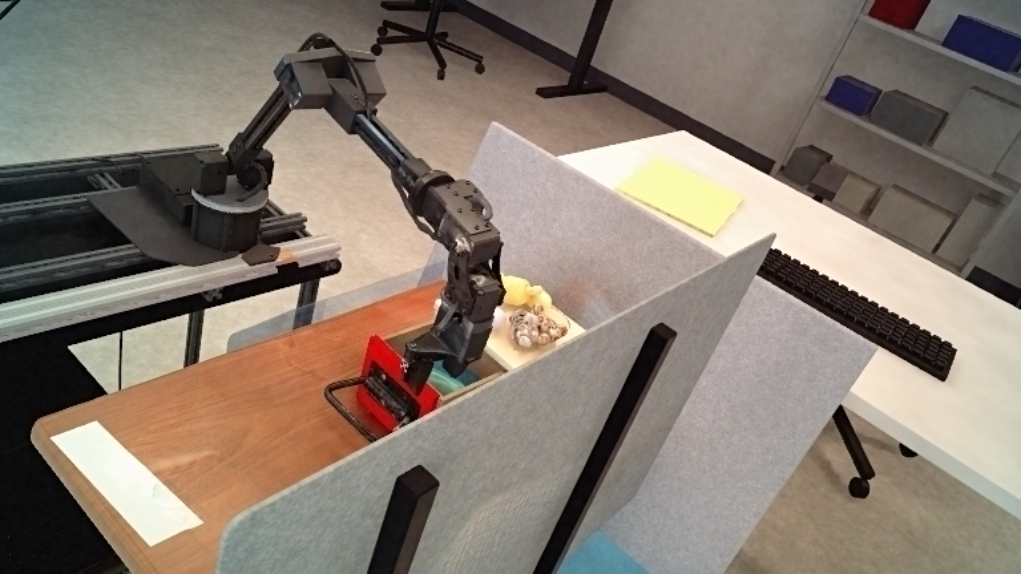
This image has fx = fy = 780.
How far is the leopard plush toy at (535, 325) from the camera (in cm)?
95.3
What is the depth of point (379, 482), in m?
0.444
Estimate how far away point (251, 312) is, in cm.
203.9
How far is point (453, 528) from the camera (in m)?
0.581
